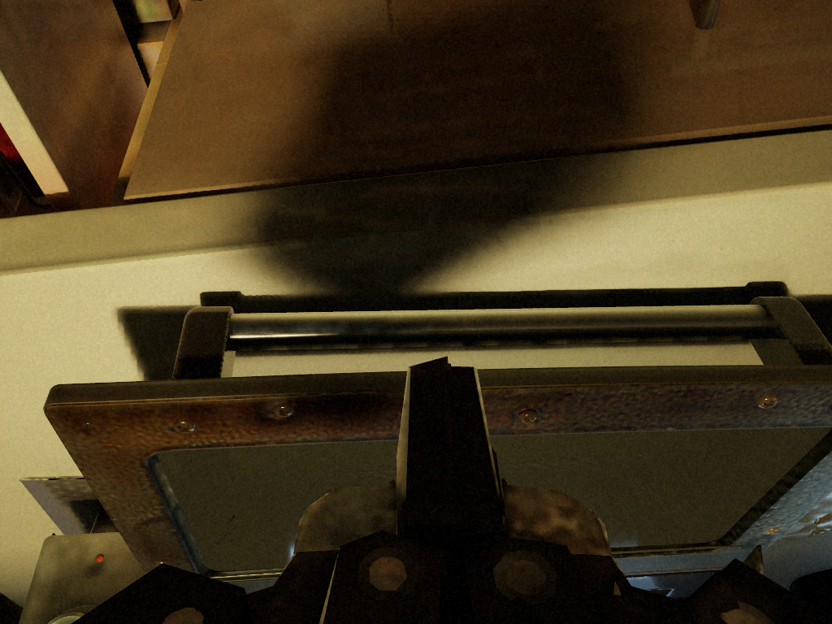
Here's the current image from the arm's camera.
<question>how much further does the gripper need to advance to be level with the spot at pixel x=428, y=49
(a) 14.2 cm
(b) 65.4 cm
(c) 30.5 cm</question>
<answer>c</answer>
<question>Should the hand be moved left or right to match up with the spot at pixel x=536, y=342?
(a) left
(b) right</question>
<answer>b</answer>
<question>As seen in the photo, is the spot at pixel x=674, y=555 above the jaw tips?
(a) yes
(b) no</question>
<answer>b</answer>
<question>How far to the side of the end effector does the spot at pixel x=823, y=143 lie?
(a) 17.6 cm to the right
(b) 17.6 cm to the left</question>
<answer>a</answer>
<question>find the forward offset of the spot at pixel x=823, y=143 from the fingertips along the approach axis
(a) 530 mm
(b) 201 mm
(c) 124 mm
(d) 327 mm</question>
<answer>b</answer>
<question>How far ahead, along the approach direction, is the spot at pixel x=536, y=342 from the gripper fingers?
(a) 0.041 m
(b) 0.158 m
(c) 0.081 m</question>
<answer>b</answer>
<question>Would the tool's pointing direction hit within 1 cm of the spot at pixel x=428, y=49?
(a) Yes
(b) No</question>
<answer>b</answer>
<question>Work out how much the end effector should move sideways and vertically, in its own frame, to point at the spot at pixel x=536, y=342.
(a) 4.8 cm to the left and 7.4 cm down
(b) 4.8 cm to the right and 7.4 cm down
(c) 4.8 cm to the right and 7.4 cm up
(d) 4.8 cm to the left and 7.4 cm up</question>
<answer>b</answer>
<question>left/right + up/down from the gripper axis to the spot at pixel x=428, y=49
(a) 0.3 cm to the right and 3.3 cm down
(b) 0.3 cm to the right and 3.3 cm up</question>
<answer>b</answer>
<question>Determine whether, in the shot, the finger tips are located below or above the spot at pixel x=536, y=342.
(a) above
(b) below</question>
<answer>b</answer>
